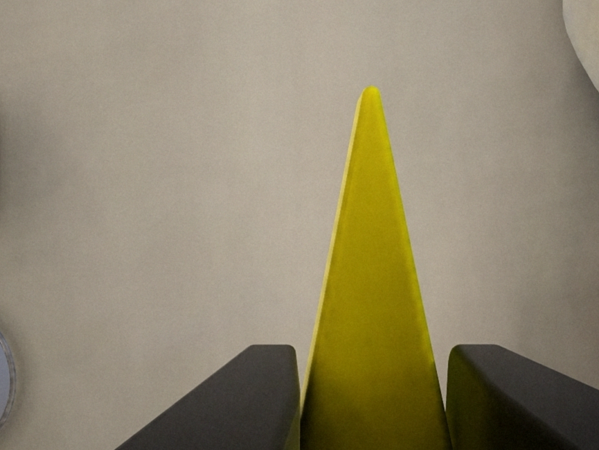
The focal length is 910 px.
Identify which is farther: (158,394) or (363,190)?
(158,394)

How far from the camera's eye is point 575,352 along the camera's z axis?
0.869 feet

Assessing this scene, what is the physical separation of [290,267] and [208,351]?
0.034 metres

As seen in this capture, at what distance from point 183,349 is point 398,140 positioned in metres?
0.086

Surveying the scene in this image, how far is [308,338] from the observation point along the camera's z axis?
264 millimetres

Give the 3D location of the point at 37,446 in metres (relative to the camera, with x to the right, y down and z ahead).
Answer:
(-0.076, 0.064, 0.265)

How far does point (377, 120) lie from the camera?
0.076 metres

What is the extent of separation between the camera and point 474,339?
0.264 meters

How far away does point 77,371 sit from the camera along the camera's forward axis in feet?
0.866

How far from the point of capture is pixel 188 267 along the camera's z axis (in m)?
0.262

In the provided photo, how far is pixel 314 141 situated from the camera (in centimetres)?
26.0

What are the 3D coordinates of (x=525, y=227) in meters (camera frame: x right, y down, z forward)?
(0.064, 0.001, 0.262)

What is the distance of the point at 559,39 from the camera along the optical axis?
0.259 m

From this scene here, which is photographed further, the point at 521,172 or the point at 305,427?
the point at 521,172

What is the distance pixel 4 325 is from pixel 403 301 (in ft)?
0.686

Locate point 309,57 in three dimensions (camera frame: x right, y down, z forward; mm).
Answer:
(3, -48, 259)

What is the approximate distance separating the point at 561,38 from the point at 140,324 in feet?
0.477

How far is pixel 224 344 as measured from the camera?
264 millimetres

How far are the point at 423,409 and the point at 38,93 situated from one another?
206 millimetres

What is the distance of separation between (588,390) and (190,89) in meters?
0.206

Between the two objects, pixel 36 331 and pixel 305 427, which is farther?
pixel 36 331
